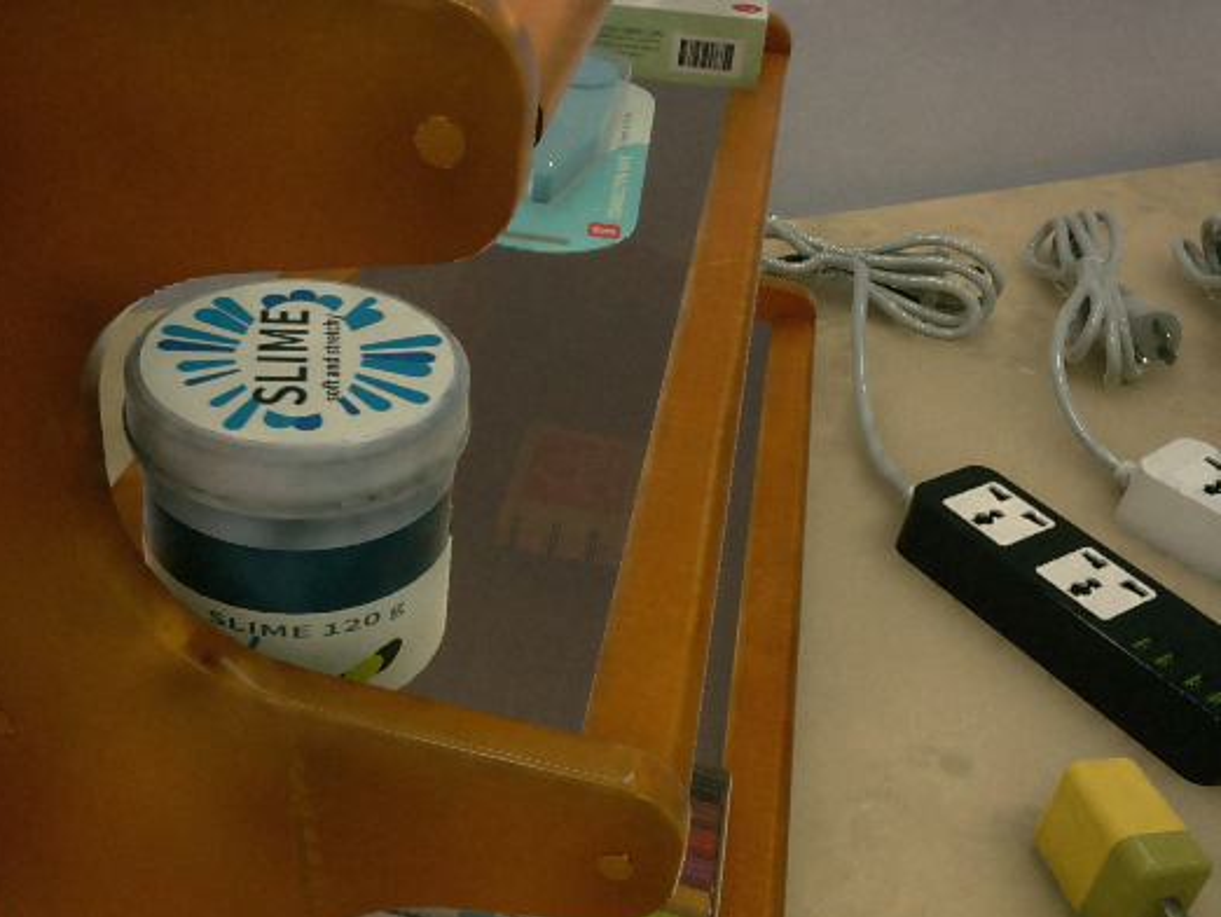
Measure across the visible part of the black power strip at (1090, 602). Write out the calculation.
Physical span ≈ 5.8 cm
Opposite edges: (1041, 666), (1125, 559)
Span in pixels = sqrt((1125 - 1041)^2 + (666 - 559)^2) = 136 px
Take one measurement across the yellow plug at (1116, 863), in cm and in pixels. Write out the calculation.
Physical span ≈ 4.4 cm
Opposite edges: (1068, 900), (1178, 817)
Span in pixels = sqrt((1178 - 1068)^2 + (900 - 817)^2) = 138 px
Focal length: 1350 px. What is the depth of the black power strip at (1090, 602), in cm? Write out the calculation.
Distance = focal length * physical span / span in pixels = 1350 * 5.8 / 136 = 57.6 cm
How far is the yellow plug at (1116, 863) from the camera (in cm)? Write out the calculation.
Distance = focal length * physical span / span in pixels = 1350 * 4.4 / 138 = 43.0 cm
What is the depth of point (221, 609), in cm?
25.3
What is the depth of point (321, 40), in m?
0.173
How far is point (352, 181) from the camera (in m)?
0.184
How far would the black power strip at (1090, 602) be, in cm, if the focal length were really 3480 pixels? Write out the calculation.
Distance = focal length * physical span / span in pixels = 3480 * 5.8 / 136 = 148.4 cm
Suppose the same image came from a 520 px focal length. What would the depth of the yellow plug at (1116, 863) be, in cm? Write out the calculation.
Distance = focal length * physical span / span in pixels = 520 * 4.4 / 138 = 16.6 cm
